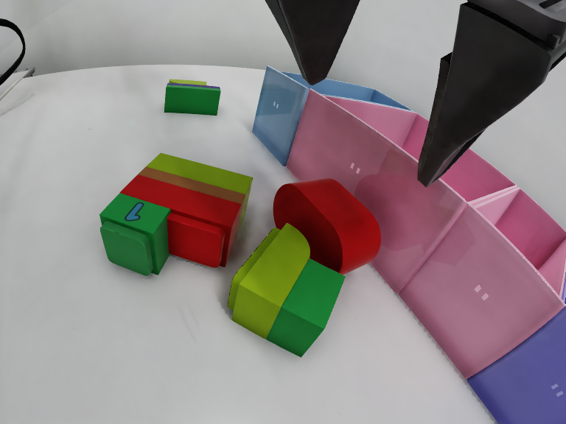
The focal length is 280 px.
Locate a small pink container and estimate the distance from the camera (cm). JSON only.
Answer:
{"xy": [498, 255], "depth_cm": 10.8}

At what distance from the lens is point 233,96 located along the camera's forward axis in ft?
1.278

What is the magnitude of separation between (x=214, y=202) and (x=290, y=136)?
0.397 feet

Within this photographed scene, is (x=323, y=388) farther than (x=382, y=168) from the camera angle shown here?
No

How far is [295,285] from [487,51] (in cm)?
10.5

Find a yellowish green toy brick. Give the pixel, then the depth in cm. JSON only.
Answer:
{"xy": [222, 174], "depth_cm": 16.5}

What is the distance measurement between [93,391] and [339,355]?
0.115 metres

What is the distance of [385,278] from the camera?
17.3 centimetres

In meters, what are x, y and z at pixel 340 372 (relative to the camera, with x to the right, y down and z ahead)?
(0.028, 0.077, 0.118)

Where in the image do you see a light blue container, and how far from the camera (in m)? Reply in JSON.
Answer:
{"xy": [287, 104], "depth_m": 0.235}

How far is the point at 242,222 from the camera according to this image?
0.185m

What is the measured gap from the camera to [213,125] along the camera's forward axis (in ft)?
0.960

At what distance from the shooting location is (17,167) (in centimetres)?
16.1

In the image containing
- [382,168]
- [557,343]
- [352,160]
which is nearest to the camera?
[557,343]

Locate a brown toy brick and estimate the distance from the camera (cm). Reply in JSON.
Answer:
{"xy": [172, 179], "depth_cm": 15.0}

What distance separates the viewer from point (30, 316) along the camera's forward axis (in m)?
0.091

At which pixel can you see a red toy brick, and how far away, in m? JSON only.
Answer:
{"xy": [208, 239], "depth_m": 0.134}

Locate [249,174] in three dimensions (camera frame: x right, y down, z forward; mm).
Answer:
(-28, -32, 233)

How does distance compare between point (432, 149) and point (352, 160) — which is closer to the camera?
point (432, 149)

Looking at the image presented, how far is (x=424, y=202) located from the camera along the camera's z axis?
0.465 feet

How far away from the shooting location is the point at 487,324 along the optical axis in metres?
0.113

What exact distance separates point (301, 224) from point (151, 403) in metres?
0.118
